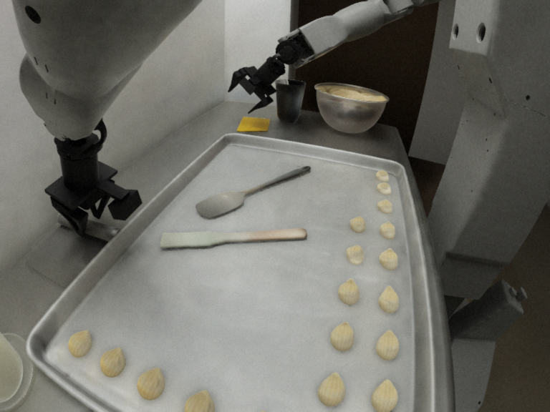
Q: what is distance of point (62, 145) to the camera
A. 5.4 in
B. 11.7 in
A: B
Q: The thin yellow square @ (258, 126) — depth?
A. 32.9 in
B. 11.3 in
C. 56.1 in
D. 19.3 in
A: A
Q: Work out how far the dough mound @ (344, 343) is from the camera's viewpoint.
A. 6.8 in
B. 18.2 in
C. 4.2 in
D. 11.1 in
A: D
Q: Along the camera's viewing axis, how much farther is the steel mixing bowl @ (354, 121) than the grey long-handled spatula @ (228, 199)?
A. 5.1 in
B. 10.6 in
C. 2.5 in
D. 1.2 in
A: B
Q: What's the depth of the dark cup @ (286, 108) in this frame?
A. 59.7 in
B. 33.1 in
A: B
